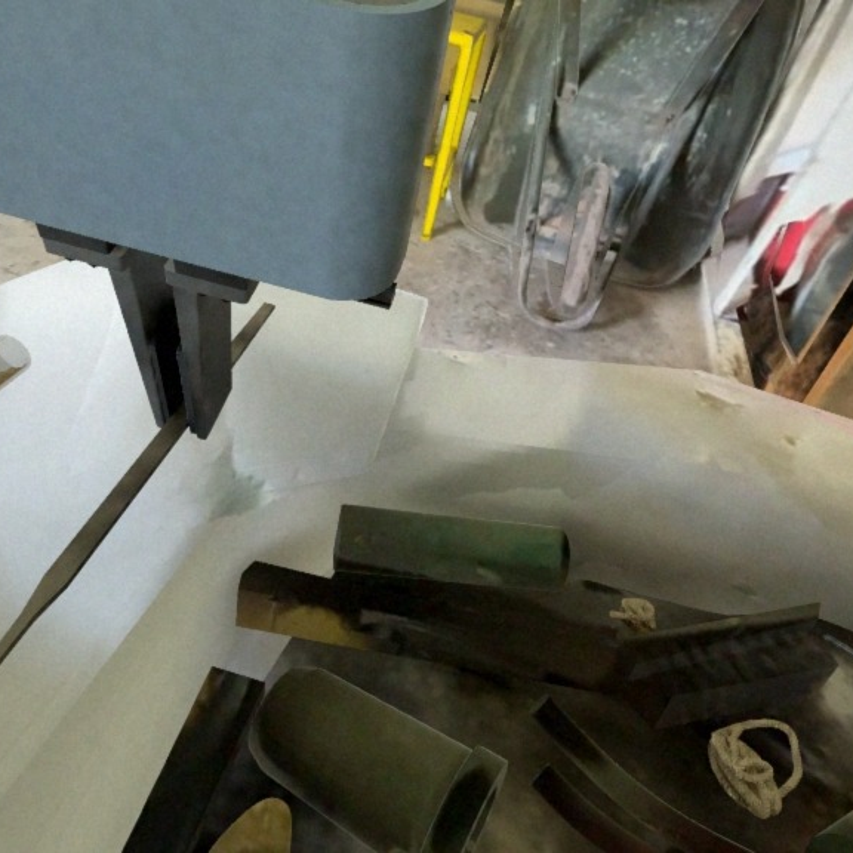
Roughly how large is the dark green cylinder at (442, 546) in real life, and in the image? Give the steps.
Actual size ≈ 12.6 cm
Edge pixels: (336, 537), (570, 559)
Apparent size = √((570 - 336)² + (559 - 537)²) = 235 px
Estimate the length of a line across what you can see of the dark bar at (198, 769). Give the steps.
Actual size ≈ 2.5 cm
Edge pixels: (169, 755), (224, 782)
Apparent size = √((224 - 169)² + (782 - 755)²) = 61 px
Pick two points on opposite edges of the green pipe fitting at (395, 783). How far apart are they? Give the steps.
Actual size ≈ 10.1 cm
Edge pixels: (254, 714), (484, 826)
Apparent size = √((484 - 254)² + (826 - 714)²) = 256 px
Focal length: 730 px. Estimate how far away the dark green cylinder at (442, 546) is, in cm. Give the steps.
Depth = focal length × actual size / apparent size = 730 × 12.6 / 235 = 39.1 cm
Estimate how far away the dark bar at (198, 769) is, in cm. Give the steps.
Depth = focal length × actual size / apparent size = 730 × 2.5 / 61 = 29.9 cm
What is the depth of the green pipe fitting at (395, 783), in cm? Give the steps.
Depth = focal length × actual size / apparent size = 730 × 10.1 / 256 = 28.8 cm
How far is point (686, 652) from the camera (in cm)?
34.4
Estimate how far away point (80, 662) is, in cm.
24.2
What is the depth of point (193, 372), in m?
0.269
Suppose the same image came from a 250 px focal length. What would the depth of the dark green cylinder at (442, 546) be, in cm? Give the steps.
Depth = focal length × actual size / apparent size = 250 × 12.6 / 235 = 13.4 cm
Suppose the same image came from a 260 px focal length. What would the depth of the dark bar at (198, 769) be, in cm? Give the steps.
Depth = focal length × actual size / apparent size = 260 × 2.5 / 61 = 10.7 cm
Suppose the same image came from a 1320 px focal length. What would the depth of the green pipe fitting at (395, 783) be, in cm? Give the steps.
Depth = focal length × actual size / apparent size = 1320 × 10.1 / 256 = 52.1 cm
